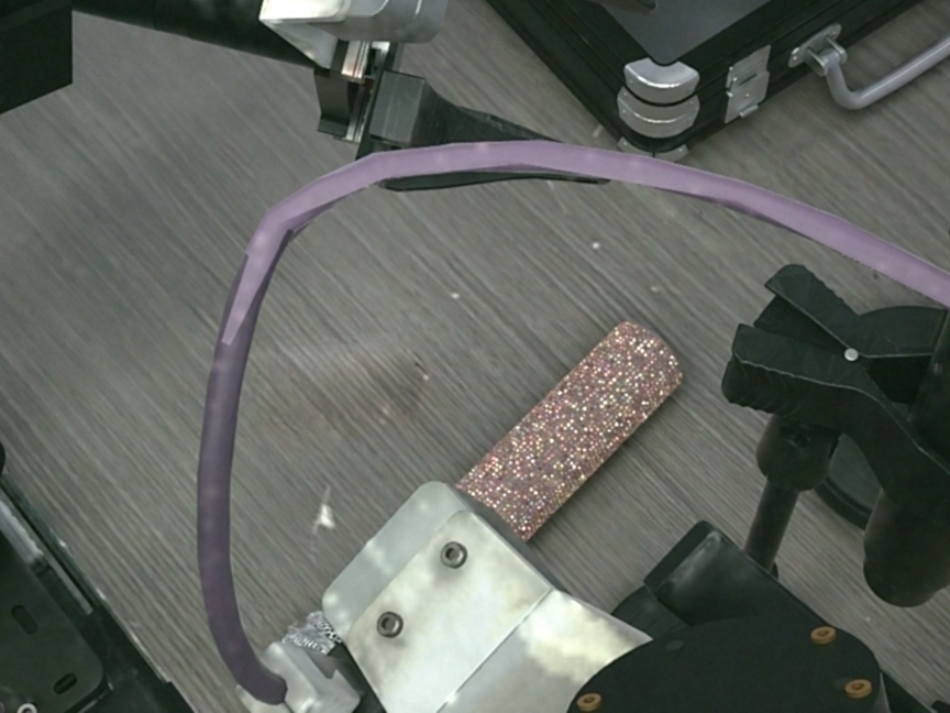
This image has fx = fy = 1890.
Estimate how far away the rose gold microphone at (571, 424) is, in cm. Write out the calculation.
True size ≈ 3.9 cm
Edges: (544, 397), (606, 459)
Apparent size = √((606 − 544)² + (459 − 397)²) = 88 px
Depth = focal length × true size / apparent size = 1890 × 3.9 / 88 = 83.8 cm
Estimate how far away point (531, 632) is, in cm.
40.0
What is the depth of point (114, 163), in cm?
94.8
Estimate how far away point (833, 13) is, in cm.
91.8
